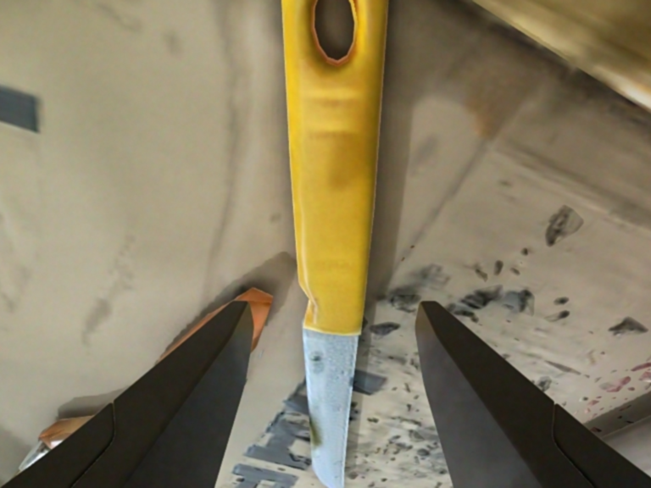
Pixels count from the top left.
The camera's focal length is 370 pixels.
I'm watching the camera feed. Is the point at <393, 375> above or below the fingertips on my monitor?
In the camera image, the point at <393, 375> is below the fingertips.
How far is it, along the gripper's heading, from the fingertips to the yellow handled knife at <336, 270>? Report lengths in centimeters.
Along the gripper's pointing direction, the yellow handled knife at <336, 270> lies ahead of the fingertips by 2.3 cm.
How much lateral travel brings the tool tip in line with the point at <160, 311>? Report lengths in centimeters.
I need to move sideways to line up with the point at <160, 311>, and the move is 6.7 cm left.
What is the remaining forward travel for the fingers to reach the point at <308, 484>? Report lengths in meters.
Projected onto the approach axis, the distance from the fingertips to the point at <308, 484> comes to 0.022 m.
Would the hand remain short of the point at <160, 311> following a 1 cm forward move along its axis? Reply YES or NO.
YES
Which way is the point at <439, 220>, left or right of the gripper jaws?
To grasp the point at <439, 220>, the jaws have to slide right.
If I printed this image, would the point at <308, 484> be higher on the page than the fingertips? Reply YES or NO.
NO.
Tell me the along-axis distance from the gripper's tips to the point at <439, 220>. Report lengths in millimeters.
The approach-axis offset between the TCP and the point at <439, 220> is 37 mm.
